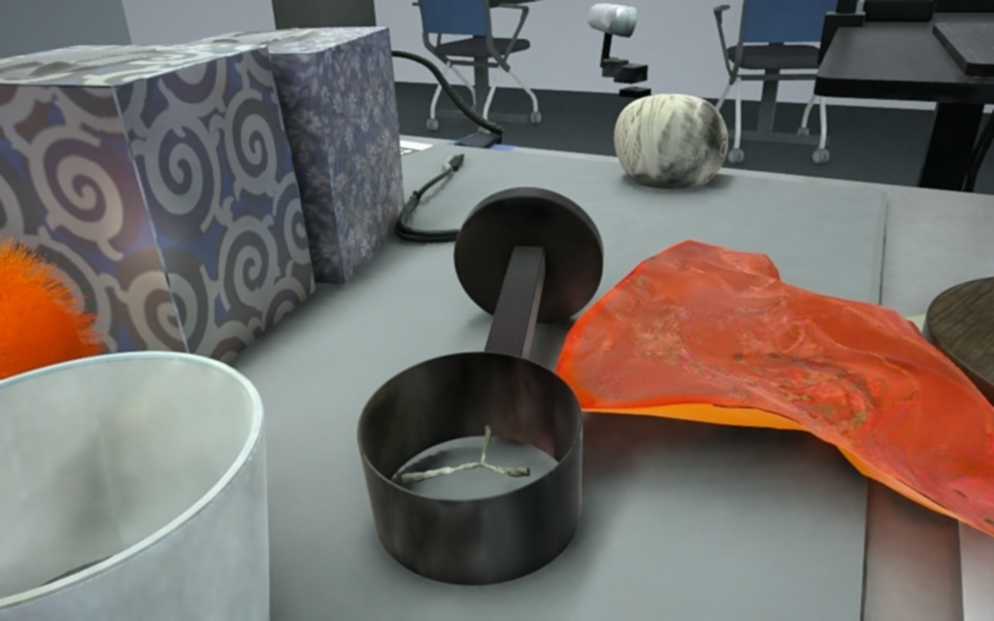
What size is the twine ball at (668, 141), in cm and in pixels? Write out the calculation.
Actual size ~ 8.6 cm
Endpoints: (614, 141), (727, 141)
Size in the image = 727 - 614 = 113 px
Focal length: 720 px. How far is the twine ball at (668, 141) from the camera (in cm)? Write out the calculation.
Depth = focal length * actual size / size in the image = 720 * 8.6 / 113 = 54.8 cm
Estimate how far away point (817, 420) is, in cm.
23.5
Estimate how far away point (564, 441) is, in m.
0.249
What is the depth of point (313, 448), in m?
0.275
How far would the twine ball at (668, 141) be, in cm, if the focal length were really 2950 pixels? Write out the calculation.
Depth = focal length * actual size / size in the image = 2950 * 8.6 / 113 = 224.5 cm
